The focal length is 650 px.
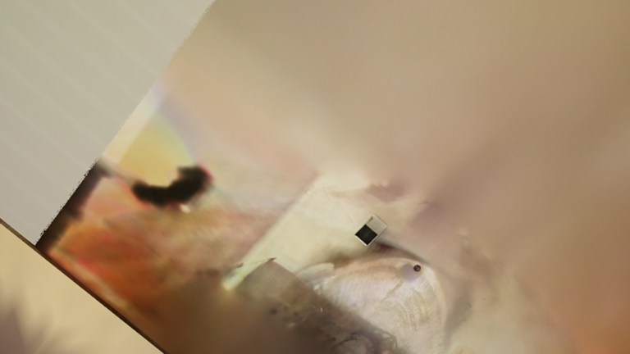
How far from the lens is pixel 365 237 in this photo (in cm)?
271.1

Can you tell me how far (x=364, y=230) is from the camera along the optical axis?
2704mm

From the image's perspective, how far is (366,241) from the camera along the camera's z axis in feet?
8.907

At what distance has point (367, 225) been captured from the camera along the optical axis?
269.7cm

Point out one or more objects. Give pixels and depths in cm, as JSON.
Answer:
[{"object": "small rectangular block", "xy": [370, 235], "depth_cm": 270.6}]
